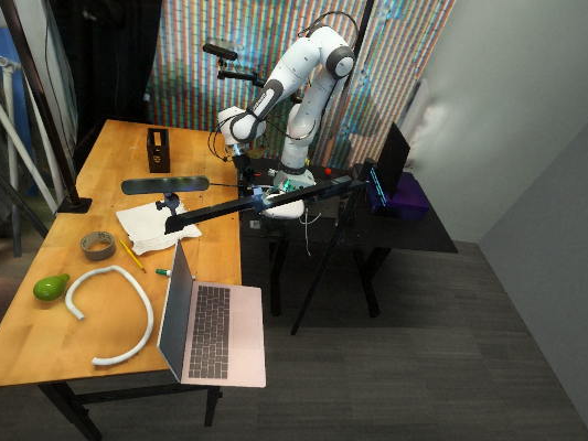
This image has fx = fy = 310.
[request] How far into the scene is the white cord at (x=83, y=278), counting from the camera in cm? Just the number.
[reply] 95.1
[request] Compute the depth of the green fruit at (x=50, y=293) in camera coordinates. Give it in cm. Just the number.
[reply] 86.5
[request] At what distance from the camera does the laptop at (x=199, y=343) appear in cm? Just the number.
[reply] 87.9
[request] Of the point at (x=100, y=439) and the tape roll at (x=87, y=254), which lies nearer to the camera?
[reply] tape roll at (x=87, y=254)
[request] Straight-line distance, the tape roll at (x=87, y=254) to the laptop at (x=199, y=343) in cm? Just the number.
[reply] 44.4
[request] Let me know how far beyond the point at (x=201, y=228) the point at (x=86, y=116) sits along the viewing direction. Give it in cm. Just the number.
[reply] 47.4
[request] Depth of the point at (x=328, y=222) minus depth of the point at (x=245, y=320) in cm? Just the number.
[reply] 57.1
